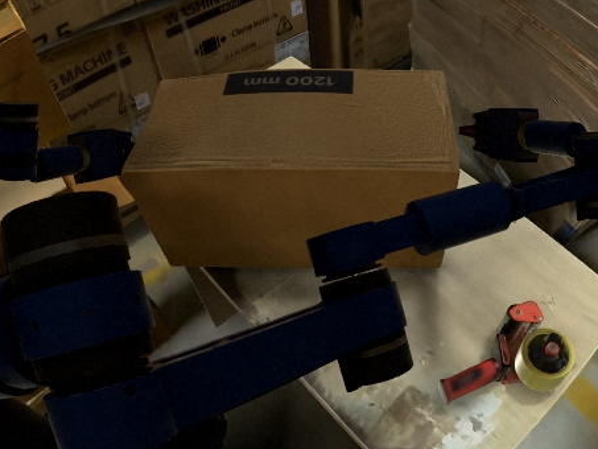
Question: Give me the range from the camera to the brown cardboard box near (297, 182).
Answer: 0.832 m

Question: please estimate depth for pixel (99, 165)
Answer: 0.806 m

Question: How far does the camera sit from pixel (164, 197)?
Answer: 0.882 m

